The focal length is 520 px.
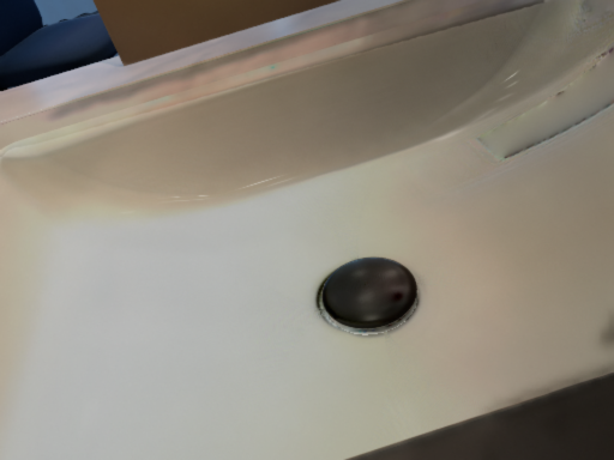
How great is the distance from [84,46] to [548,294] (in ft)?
5.94

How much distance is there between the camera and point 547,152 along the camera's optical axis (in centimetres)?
41.8

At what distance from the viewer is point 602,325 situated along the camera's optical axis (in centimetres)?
30.7

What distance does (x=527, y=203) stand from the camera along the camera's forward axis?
395 millimetres

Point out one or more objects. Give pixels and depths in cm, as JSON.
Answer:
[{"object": "dark drain plug", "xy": [378, 285], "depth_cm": 36.6}]

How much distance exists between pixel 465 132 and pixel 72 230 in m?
0.36

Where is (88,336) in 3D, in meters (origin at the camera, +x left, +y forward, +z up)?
(0.153, 0.363, -0.074)

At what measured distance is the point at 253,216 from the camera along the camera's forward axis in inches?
18.51

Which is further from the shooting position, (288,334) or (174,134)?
(174,134)

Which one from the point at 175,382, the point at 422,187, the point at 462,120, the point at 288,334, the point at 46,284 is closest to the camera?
the point at 175,382

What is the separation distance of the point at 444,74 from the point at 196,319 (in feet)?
1.04

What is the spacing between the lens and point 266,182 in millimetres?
495

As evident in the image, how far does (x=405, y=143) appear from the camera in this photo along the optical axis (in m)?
0.49

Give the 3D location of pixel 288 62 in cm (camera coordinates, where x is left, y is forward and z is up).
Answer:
(1.7, 46.5, 15.0)

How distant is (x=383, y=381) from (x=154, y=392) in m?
0.14

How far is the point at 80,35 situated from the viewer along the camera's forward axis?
72.87 inches

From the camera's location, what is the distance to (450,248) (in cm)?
38.9
